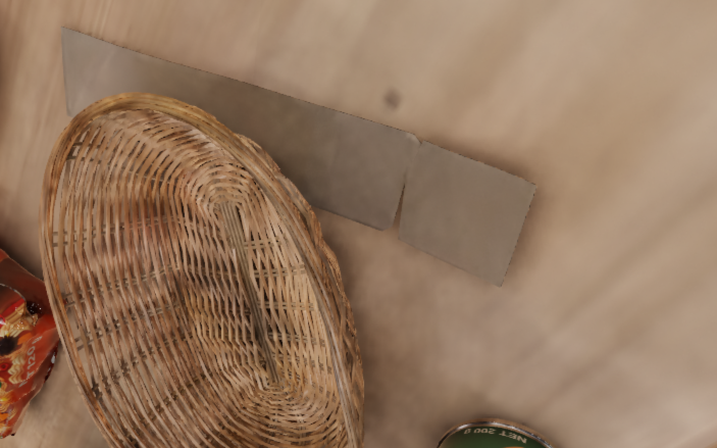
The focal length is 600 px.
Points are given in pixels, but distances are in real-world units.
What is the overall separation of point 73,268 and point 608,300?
237mm

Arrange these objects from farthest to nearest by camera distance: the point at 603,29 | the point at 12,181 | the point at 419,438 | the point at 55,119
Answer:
the point at 12,181, the point at 55,119, the point at 419,438, the point at 603,29

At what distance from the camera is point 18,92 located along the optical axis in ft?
1.061

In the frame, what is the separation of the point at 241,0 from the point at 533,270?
0.536ft

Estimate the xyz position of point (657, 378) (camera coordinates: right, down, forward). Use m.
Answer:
(0.116, 0.060, 0.236)

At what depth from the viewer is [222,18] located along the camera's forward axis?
25.8 centimetres

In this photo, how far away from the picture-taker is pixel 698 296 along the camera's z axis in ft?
0.722

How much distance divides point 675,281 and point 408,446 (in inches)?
5.91

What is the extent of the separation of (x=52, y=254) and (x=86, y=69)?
0.311 ft

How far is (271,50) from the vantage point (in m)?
0.254

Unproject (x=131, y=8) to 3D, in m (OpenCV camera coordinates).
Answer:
(-0.105, -0.099, 0.275)

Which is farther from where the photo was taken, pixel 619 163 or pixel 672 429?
pixel 672 429

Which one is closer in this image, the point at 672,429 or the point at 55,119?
the point at 672,429

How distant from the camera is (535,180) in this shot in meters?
0.229

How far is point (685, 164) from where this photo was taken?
207mm

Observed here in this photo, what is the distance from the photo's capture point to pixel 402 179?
248 mm

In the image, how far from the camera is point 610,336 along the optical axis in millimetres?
238
